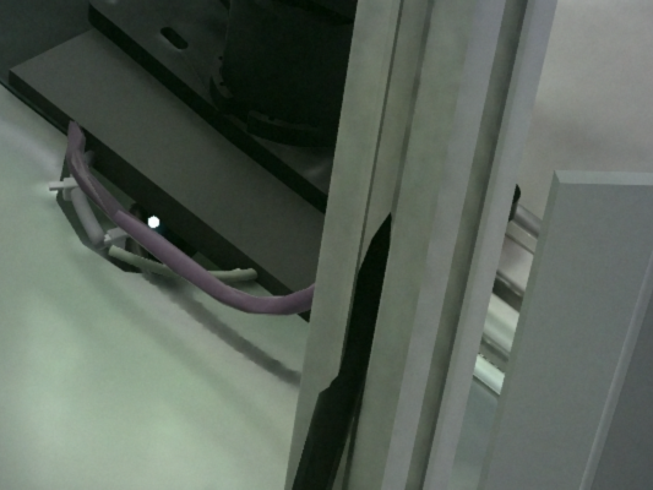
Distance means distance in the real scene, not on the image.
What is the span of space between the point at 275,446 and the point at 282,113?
0.496 ft

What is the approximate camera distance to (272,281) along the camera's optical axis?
2.879 feet

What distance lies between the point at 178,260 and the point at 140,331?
3.1 cm

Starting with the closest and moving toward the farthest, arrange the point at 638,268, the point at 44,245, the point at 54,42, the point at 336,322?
1. the point at 638,268
2. the point at 336,322
3. the point at 44,245
4. the point at 54,42

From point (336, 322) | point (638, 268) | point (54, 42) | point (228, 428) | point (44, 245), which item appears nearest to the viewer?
point (638, 268)

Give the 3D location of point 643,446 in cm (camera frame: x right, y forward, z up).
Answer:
(6.8, 49.4, -4.3)

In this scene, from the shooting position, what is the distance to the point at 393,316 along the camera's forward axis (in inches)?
20.13

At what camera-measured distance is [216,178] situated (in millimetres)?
913

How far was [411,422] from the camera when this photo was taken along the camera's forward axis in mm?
537

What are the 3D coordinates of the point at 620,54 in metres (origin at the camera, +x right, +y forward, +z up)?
(0.131, 1.023, 0.085)

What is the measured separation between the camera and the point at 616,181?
1.560ft

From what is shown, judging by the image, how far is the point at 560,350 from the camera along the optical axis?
1.665ft

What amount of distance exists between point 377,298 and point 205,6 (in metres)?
0.470

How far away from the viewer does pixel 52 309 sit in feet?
2.832

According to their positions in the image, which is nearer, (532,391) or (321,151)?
(532,391)

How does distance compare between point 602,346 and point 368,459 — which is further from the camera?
point 368,459

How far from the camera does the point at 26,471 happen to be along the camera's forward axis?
2.645 feet

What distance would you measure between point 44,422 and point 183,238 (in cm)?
11.7

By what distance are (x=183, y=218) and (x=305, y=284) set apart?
61 mm

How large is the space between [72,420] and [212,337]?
67 mm

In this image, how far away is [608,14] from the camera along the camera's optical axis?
1.044 m

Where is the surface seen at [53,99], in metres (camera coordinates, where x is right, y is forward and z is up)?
(-0.111, 0.935, 0.059)
